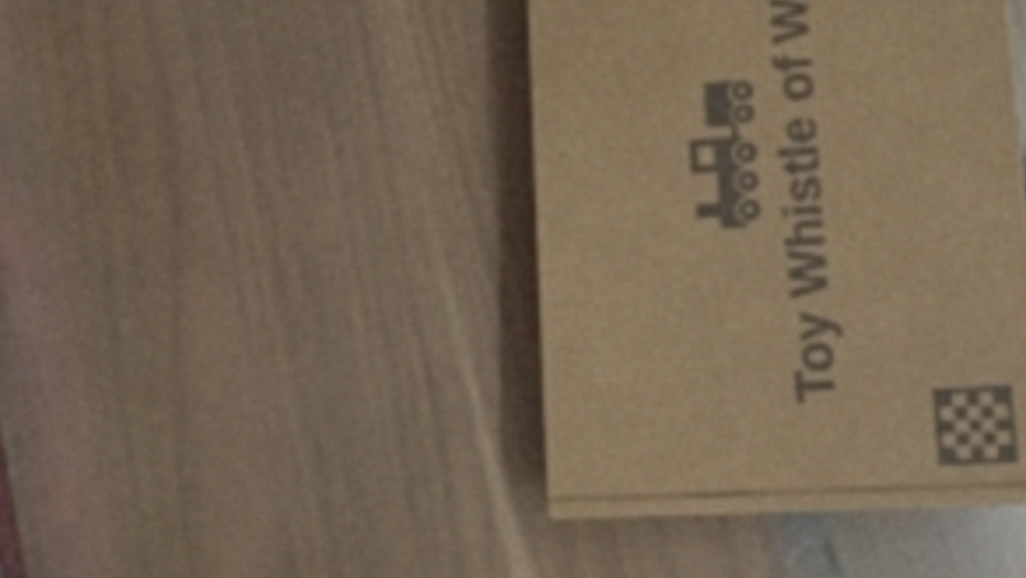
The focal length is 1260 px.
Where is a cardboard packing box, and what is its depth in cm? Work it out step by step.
Location: (761, 1)
Endpoints: (532, 171), (1022, 148)
Span in the image = √((1022 - 532)² + (171 - 148)²) = 491 px
Actual span ≈ 14.3 cm
Depth = focal length · actual span / span in the image = 1260 · 14.3 / 491 = 36.7 cm
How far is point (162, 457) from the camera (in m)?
0.46
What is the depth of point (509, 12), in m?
0.46
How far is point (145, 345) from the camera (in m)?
0.46
